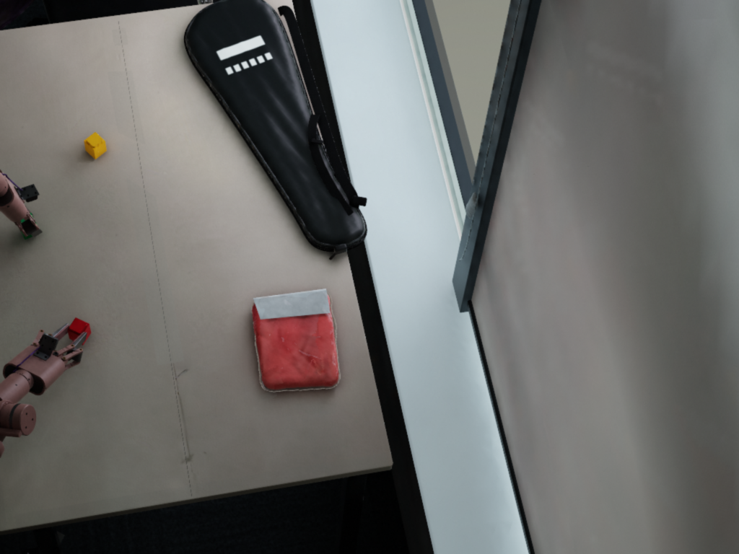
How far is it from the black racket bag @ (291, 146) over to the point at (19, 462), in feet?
Roughly 2.9 ft.

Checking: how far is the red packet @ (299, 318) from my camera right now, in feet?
11.8 ft from the camera.

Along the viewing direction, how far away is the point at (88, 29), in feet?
Depth: 12.9 ft.

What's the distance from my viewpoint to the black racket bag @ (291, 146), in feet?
Roughly 12.4 ft from the viewpoint.

